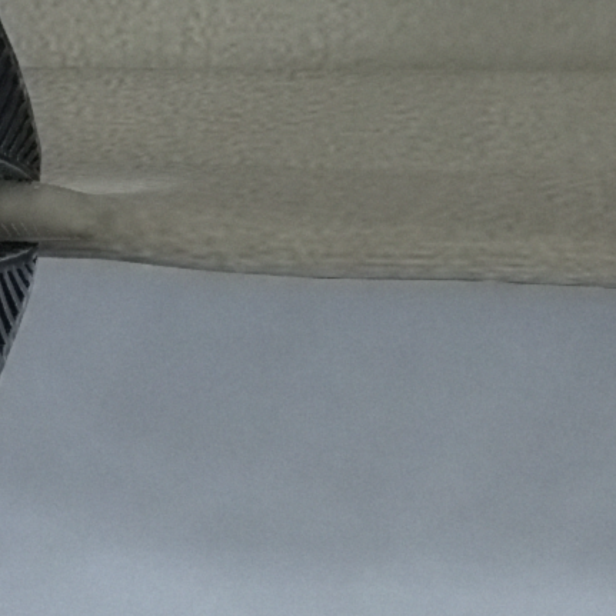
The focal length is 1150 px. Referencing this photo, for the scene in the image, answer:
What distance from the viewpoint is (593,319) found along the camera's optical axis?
263 millimetres

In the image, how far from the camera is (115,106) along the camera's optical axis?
27.1cm

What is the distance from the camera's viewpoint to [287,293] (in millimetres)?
277

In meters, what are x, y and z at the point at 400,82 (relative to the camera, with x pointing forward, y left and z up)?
(0.267, -0.022, 0.053)

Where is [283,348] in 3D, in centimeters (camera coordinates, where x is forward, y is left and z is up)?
(27.6, 0.6, -0.9)

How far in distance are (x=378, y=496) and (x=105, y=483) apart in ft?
0.213

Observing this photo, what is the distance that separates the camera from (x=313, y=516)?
271 millimetres

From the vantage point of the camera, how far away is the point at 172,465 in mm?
278

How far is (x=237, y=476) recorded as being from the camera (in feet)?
0.901

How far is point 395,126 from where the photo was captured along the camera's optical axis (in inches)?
9.93

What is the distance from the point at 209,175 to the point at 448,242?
5.6 cm

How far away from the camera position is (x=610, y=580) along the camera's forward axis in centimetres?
25.7

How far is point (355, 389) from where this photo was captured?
272mm

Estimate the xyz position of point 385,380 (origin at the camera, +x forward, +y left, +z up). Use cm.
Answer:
(27.0, -1.8, -1.7)

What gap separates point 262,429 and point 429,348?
4.4 centimetres

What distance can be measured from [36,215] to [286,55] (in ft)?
0.339
